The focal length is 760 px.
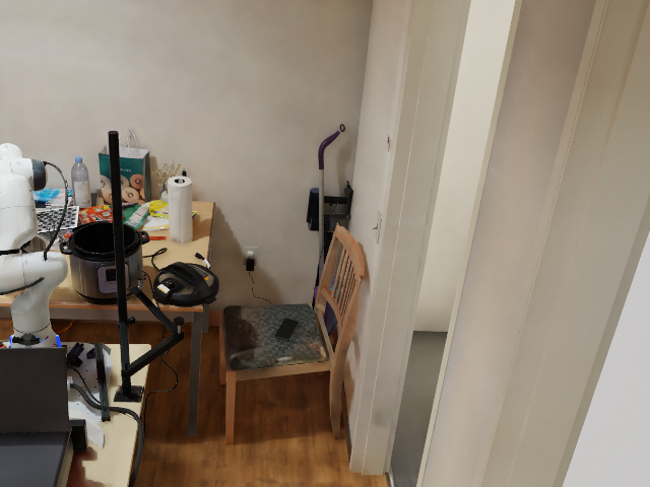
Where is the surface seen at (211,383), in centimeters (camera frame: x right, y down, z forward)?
(-55.7, 68.7, 374.9)

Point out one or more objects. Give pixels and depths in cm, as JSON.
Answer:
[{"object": "mop", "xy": [326, 142], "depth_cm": 356.0}, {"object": "clear bottle", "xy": [81, 194], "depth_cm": 347.9}, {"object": "white paper roll", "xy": [181, 186], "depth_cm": 324.2}, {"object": "wooden chair", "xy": [268, 355], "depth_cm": 323.0}]

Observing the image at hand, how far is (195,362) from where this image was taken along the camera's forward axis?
3.21m

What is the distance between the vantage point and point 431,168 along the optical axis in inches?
101.80

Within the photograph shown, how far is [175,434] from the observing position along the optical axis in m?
3.43

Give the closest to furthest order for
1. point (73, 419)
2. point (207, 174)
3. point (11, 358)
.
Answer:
1. point (11, 358)
2. point (73, 419)
3. point (207, 174)

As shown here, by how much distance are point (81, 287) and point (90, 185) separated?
0.93 meters

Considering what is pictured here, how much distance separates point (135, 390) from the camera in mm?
2471

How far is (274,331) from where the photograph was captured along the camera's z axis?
3.35 metres

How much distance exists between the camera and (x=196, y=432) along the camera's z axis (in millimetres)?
3421

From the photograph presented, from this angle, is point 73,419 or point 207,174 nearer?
point 73,419

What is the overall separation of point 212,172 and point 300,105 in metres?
0.54

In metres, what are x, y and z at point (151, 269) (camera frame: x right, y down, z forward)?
(-0.723, 0.108, 3.182)

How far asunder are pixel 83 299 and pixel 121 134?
0.95 m

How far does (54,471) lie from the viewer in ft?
6.56

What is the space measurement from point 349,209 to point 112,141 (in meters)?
1.87

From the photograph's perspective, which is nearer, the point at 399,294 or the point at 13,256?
the point at 13,256

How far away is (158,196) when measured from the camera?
3.73 meters
